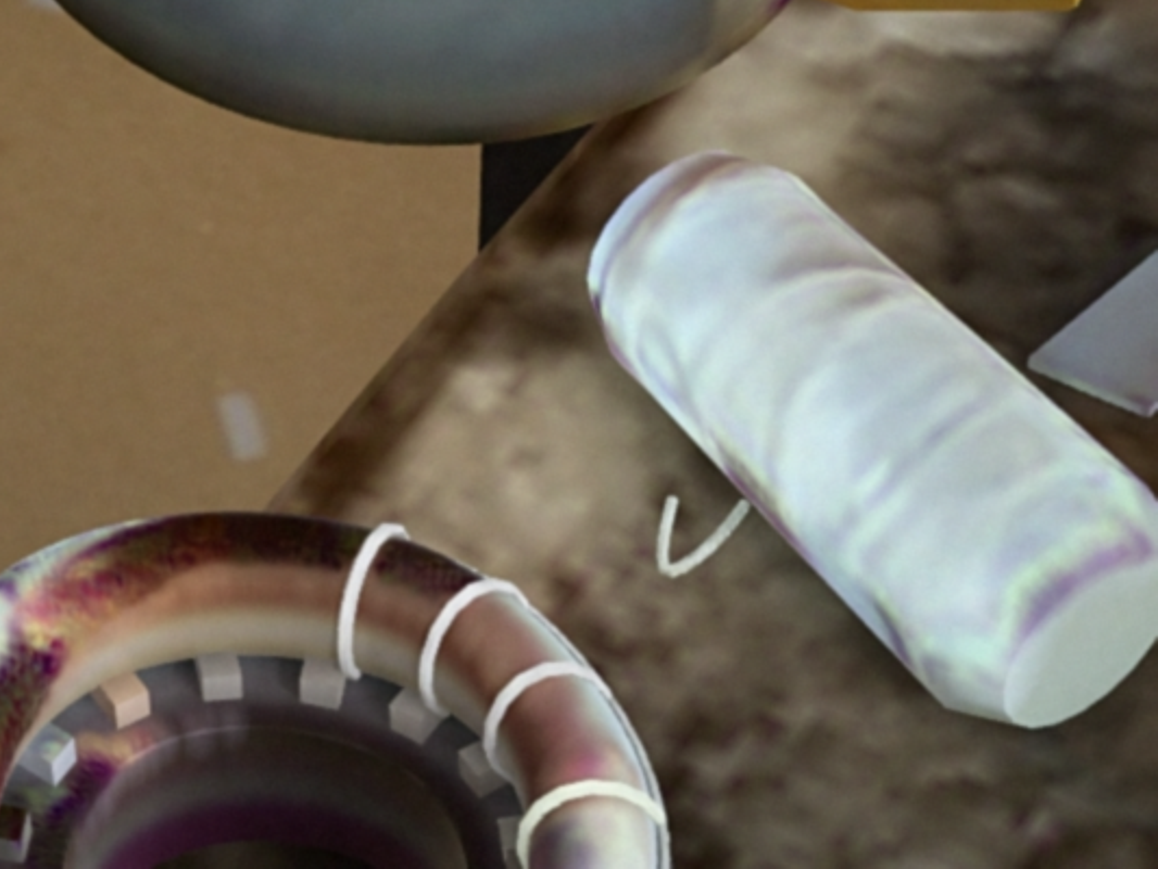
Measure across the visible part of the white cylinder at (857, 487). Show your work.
Physical span ≈ 8.0 cm
Edge pixels: (593, 255), (1098, 699)
Apparent span = √((1098 - 593)² + (699 - 255)²) = 672 px
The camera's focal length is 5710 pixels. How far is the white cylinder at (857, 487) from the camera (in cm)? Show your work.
Distance = focal length × physical span / apparent span = 5710 × 8.0 / 672 = 68.0 cm
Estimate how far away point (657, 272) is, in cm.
67.0
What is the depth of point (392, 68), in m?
0.479
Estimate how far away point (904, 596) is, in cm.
64.1
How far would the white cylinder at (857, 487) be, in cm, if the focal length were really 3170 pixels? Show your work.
Distance = focal length × physical span / apparent span = 3170 × 8.0 / 672 = 37.7 cm
